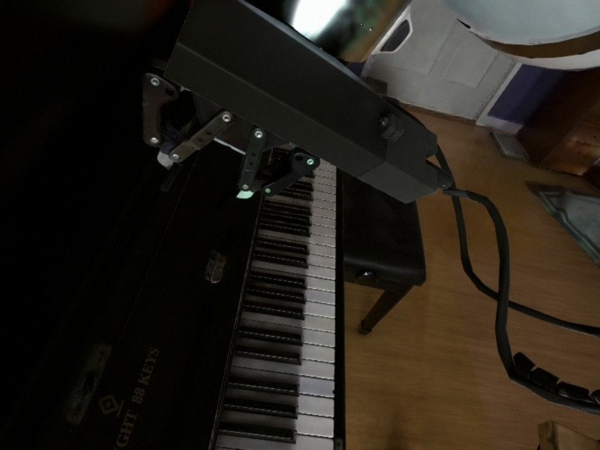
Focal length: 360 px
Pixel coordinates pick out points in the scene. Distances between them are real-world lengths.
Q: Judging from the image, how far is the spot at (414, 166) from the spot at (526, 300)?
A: Approx. 188.0 cm.
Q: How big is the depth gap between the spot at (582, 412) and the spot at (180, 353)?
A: Approx. 102.5 cm.
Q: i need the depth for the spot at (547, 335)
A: Approx. 159.9 cm.
